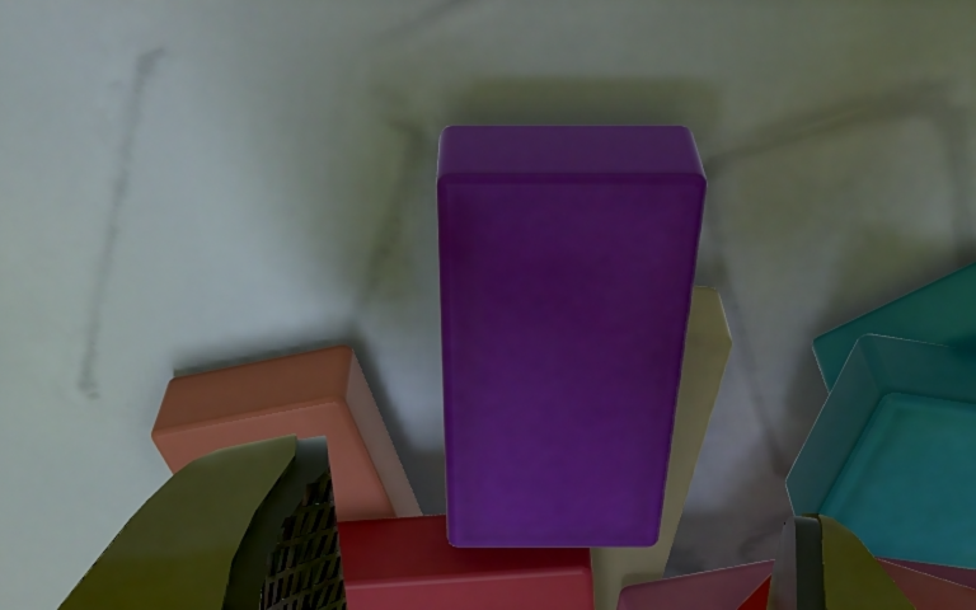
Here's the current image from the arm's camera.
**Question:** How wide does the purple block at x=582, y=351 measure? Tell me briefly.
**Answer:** Around 2.9 centimeters, I'd say.

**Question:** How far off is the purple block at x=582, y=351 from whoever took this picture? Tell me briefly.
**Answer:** Depth: 13.4 centimeters.

